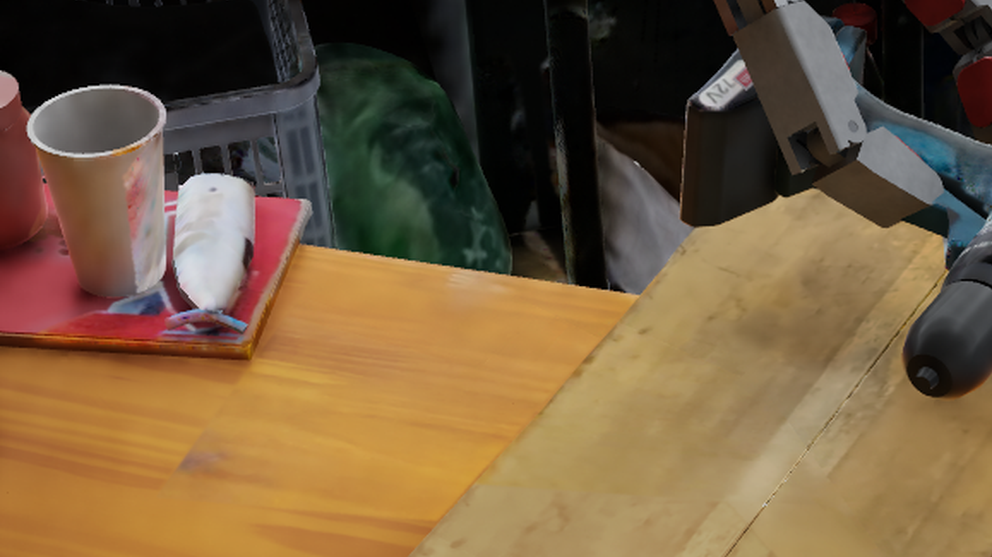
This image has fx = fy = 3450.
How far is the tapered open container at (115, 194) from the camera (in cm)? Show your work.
Physical span: about 10.7 cm
Opposite edges: (96, 86), (96, 294)
Span in pixels = 294 - 86 = 208 px
Distance = focal length * physical span / span in pixels = 3450 * 10.7 / 208 = 177.5 cm
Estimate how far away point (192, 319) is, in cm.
173.4
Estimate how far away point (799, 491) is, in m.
1.595
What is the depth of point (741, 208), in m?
1.685
